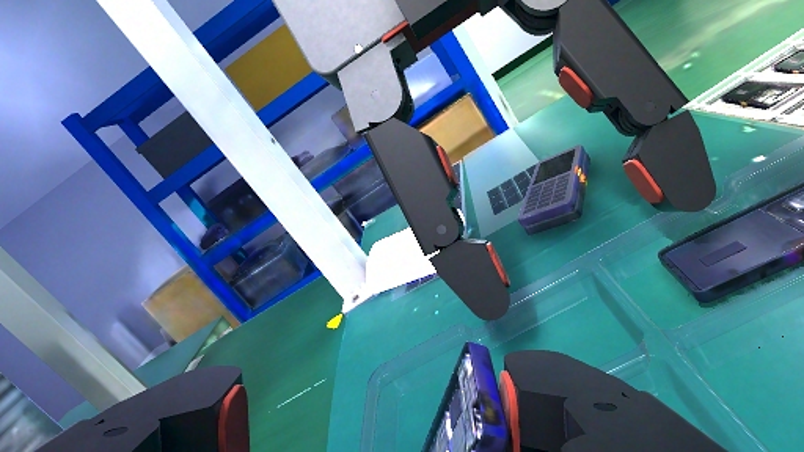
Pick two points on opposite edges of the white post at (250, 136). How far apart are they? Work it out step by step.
Physical size ≈ 5.6 cm
Edges: (225, 156), (265, 125)
Size in pixels = sqrt((265 - 225)^2 + (156 - 125)^2) = 51 px
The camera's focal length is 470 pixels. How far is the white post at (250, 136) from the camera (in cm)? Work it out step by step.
Depth = focal length * physical size / size in pixels = 470 * 5.6 / 51 = 51.6 cm
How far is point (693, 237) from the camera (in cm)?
29.0
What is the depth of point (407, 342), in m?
0.40
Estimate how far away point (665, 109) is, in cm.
26.6
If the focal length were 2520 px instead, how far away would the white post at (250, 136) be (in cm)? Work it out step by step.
Depth = focal length * physical size / size in pixels = 2520 * 5.6 / 51 = 276.7 cm
